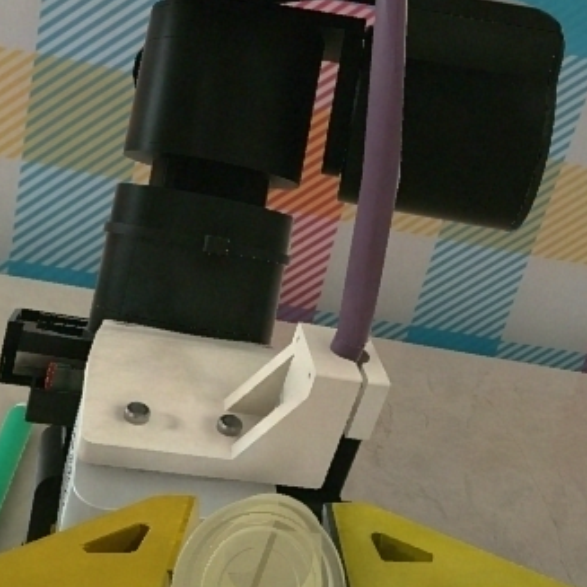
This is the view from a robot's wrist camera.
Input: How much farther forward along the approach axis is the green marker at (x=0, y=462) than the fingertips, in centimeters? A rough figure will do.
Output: I'd say 25 cm.
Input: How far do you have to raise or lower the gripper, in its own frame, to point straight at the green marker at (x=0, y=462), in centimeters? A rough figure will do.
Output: It's 21 cm down.
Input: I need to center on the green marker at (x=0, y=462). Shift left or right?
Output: Confirmed: left.
